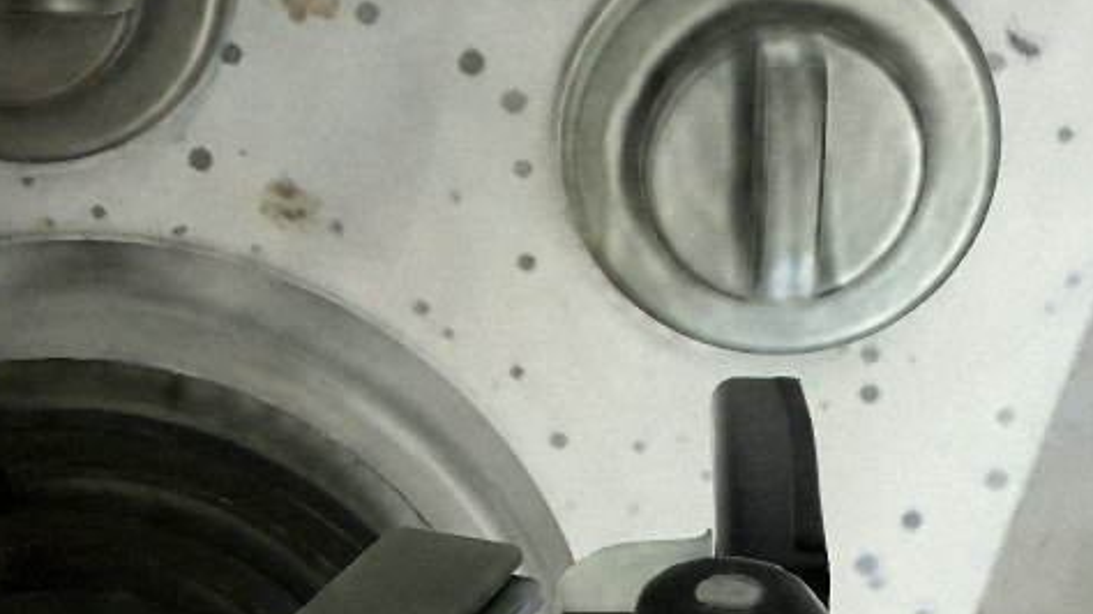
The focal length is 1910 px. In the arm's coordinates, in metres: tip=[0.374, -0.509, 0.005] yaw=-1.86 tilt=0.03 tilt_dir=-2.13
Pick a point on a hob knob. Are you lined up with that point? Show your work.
Hob knob: at (766, 141)
Spot straight below the gripper: (914, 207)
Error right in the picture ≈ -0.018 m
Error up in the picture ≈ 0.012 m
Picture right, in the arm's axes = (cos(yaw), sin(yaw)) = (cos(-1.86), sin(-1.86)) = (-0.285, -0.958)
Picture up, in the arm's axes = (-sin(yaw), cos(yaw)) = (0.958, -0.285)
Move = error right × picture right + error up × picture up = -0.018 × (-0.285, -0.958) + 0.012 × (0.958, -0.285) = (0.017, 0.014) m
Target = tip + move = (0.374, -0.509) + (0.017, 0.014) = (0.391, -0.495) m
Length of the move = √(0.017² + 0.014²) = 0.022 m
Lined up (within 0.02 m)? 0.022 ≥ 0.02, so no
